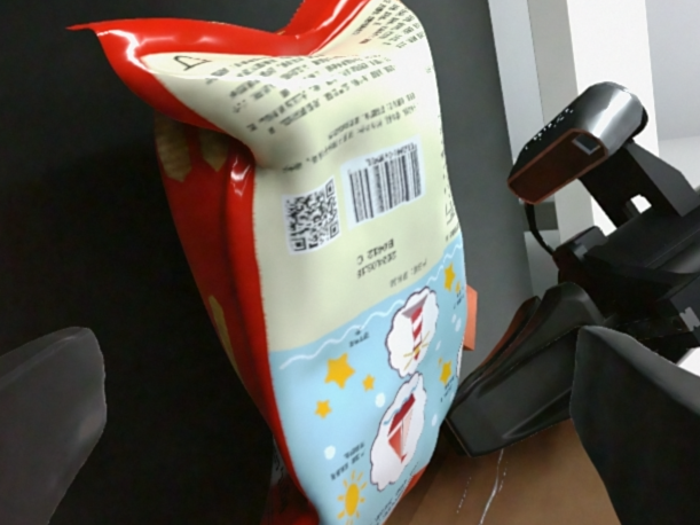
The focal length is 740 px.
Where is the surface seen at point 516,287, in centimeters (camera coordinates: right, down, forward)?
(14.0, 2.1, 62.0)

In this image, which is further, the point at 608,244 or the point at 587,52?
the point at 587,52

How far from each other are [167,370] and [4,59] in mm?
109

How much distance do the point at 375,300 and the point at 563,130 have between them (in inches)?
4.93

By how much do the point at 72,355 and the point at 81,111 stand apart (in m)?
0.11

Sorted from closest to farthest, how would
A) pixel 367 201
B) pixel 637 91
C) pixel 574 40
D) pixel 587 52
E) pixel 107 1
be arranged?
1. pixel 367 201
2. pixel 107 1
3. pixel 574 40
4. pixel 587 52
5. pixel 637 91

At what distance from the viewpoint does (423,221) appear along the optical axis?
225 millimetres

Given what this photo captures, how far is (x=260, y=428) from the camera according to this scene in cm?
29.4

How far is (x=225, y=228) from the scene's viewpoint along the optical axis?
193mm

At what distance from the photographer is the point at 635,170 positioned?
0.31 m

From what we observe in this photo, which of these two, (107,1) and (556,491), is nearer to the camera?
(107,1)

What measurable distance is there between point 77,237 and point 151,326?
1.61 inches

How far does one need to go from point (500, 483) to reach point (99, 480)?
0.585ft

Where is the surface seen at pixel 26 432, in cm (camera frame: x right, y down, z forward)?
(-5.6, 2.9, 12.7)

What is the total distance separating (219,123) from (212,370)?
11.9cm

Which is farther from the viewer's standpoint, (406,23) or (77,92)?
(406,23)

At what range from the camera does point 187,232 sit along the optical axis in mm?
211

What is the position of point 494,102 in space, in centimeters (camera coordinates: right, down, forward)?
(11.6, -12.8, 59.1)

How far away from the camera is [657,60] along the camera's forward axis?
177.1cm

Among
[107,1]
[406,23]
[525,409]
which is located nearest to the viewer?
[107,1]

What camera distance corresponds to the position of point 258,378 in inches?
7.95

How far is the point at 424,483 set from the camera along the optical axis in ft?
1.13

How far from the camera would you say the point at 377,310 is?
21.7 centimetres
